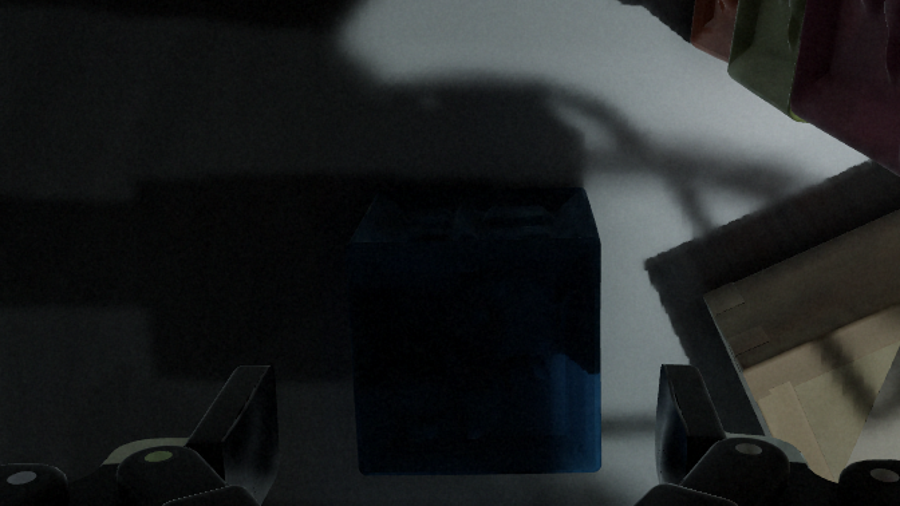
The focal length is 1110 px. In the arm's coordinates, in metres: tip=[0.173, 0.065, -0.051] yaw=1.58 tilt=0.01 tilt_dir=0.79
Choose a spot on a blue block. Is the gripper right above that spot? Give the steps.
Blue block: pixel (457, 342)
Where the gripper would land: (471, 350)
Gap right in the image ≈ -0.003 m
Gap up in the image ≈ 0.001 m
Image right, in the arm's axes = (cos(yaw), sin(yaw)) = (cos(1.58), sin(1.58)) = (-0.009, 1.000)
Image up, in the arm's axes = (-sin(yaw), cos(yaw)) = (-1.000, -0.009)
Move = gap right * image right + gap up * image up = -0.003 * (-0.009, 1.000) + 0.001 * (-1.000, -0.009) = (-0.001, -0.003) m
New position = tip + move = (0.173, 0.065) + (-0.001, -0.003) = (0.172, 0.062) m
Length of the move = sqrt((-0.001)^2 + (-0.003)^2) = 0.003 m
Lined up (within 0.02 m)? 0.003 < 0.02, so yes
